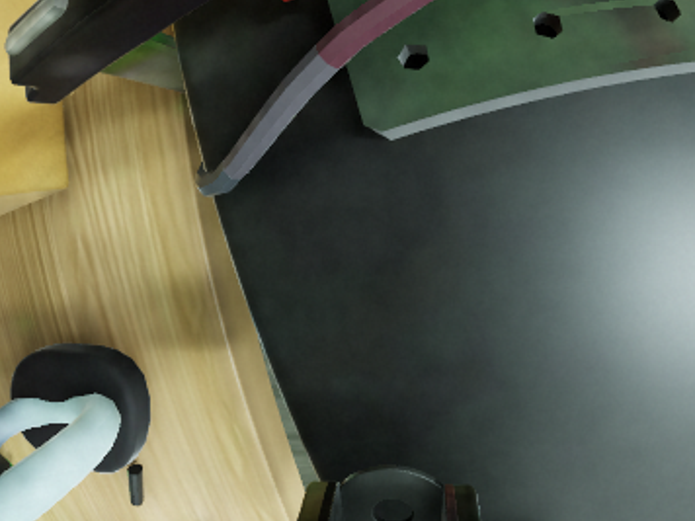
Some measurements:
### Which one is farther, camera-wise: the spot at pixel 535,88 or the spot at pixel 137,203?
The spot at pixel 137,203.

### Is the spot at pixel 90,453 less than 9.4 centimetres out from the lens? True or false?
False.

### whats closer to the camera the spot at pixel 656,198 or the spot at pixel 330,354
The spot at pixel 656,198.

### How far away from the viewer does the spot at pixel 442,383 sit?
~9.7 centimetres.

### Would you say the spot at pixel 625,155 sits under 4.9 centimetres away from the camera? True or false?
False.

### How far apart, point to point, are the spot at pixel 330,354 and the spot at pixel 137,203?
~15.8 centimetres.

### Tell me the distance between the spot at pixel 625,155 and the spot at pixel 90,453.
~21.4 centimetres.

